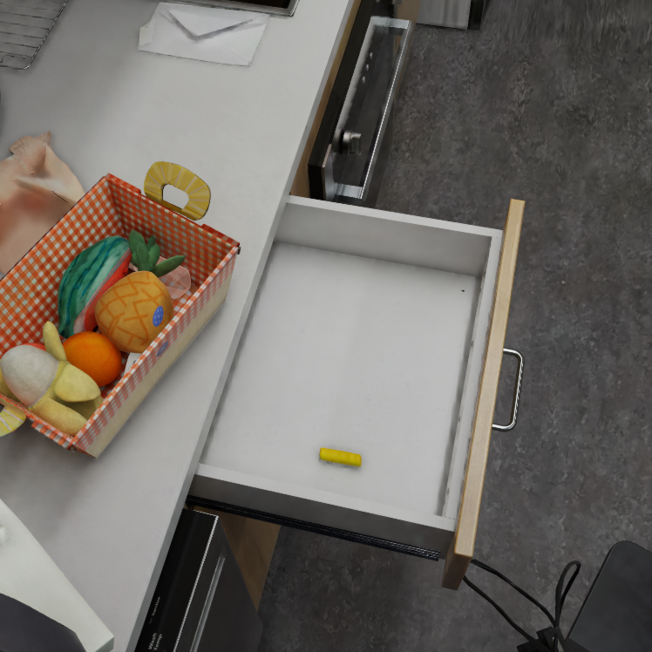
Report the depth value at the wire rack at 34,56. Answer in cm. 109.0 centimetres.
What is the distance between the camera and the yellow toy fry at 337,456? Answer in cm. 96.2 centimetres.
How do the point at 67,118 and the toy pineapple at 144,302 compare, which is closer to the camera? The toy pineapple at 144,302.
Estimate the distance between the camera and the point at 138,237. Answer in cm. 87.7 centimetres.
